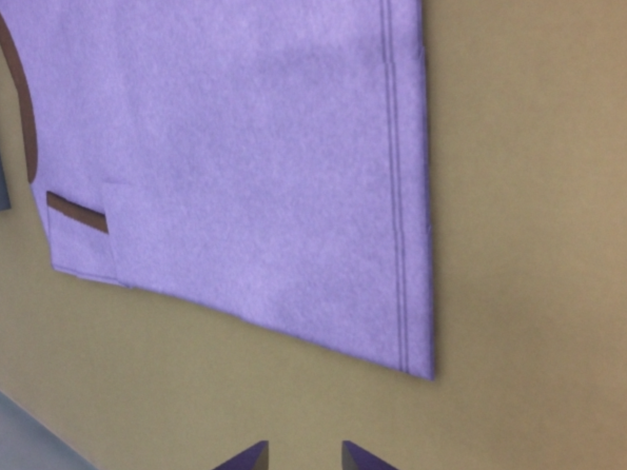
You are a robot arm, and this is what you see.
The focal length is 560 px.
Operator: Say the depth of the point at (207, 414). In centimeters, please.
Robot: 45.2 centimeters.
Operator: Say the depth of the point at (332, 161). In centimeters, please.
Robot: 29.8 centimeters.
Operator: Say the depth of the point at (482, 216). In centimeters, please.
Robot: 25.9 centimeters.
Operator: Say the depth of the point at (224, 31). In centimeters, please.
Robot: 32.2 centimeters.
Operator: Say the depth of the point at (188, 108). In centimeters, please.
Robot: 36.0 centimeters.
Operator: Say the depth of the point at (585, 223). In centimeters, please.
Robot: 23.1 centimeters.
